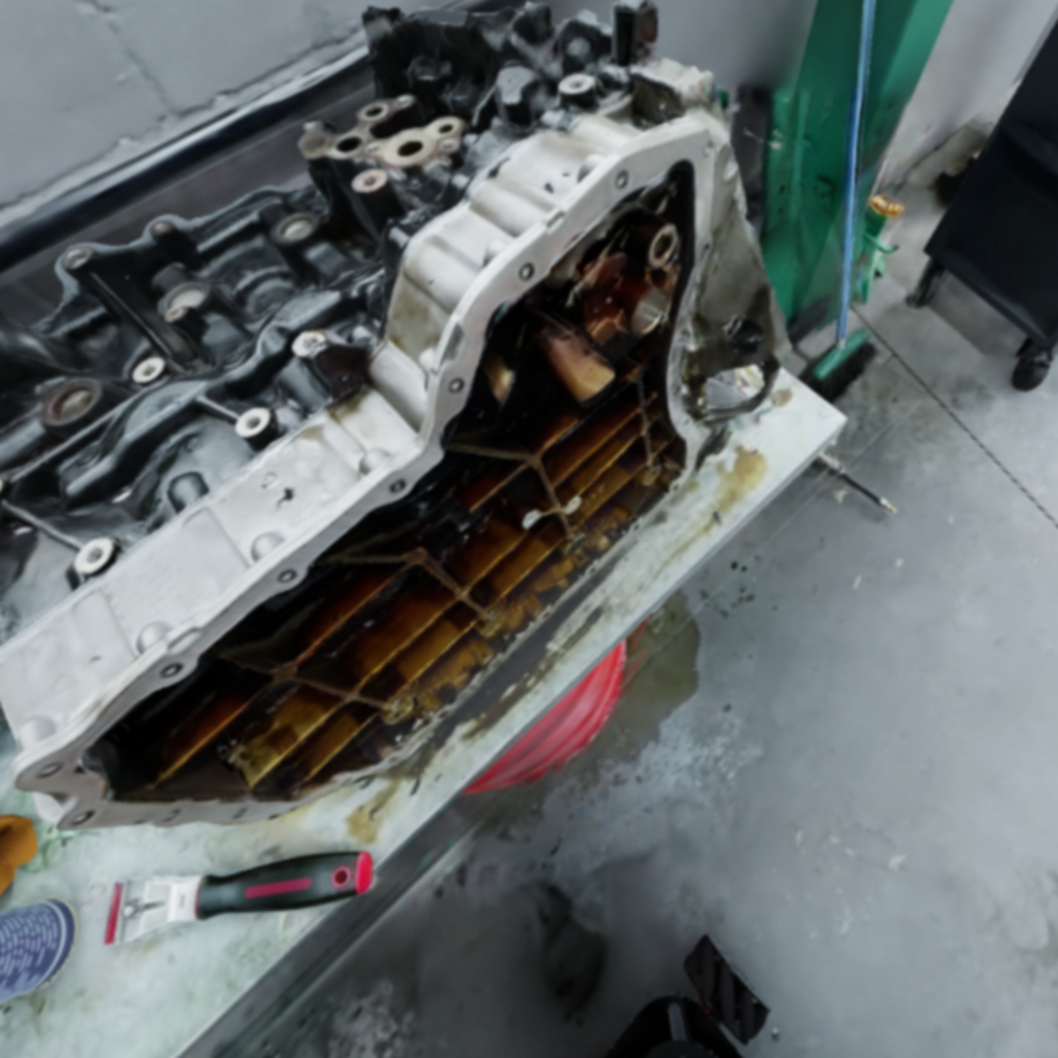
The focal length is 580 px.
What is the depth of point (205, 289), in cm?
37.9
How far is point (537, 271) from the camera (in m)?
0.240
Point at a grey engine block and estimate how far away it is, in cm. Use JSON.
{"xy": [466, 431], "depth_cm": 30.2}
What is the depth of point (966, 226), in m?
1.489
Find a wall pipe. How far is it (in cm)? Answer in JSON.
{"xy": [113, 181], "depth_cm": 50.1}
